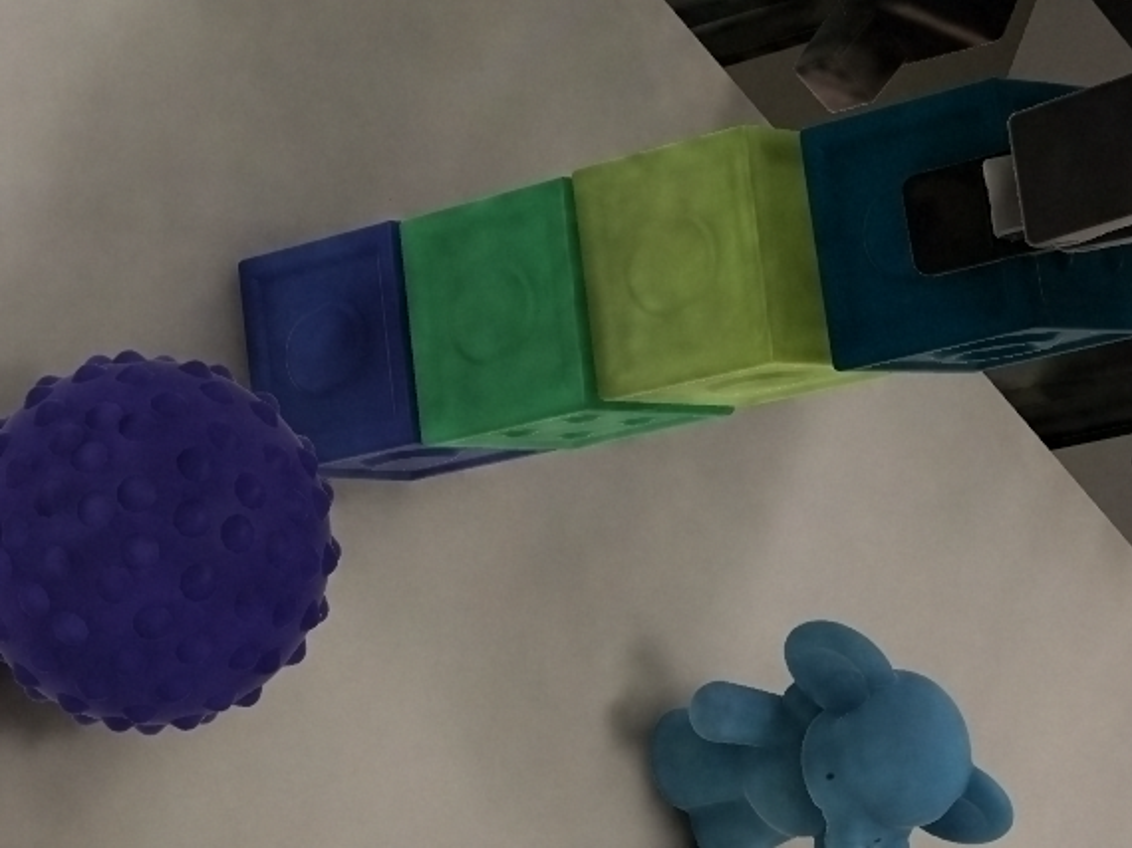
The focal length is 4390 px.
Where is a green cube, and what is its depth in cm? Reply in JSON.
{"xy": [529, 372], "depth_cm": 101.3}
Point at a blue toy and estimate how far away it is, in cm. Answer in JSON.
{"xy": [797, 765], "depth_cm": 113.6}
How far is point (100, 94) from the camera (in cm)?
105.1
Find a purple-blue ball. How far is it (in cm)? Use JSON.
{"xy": [165, 511], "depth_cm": 93.8}
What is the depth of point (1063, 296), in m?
0.930
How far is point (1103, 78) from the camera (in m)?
2.587
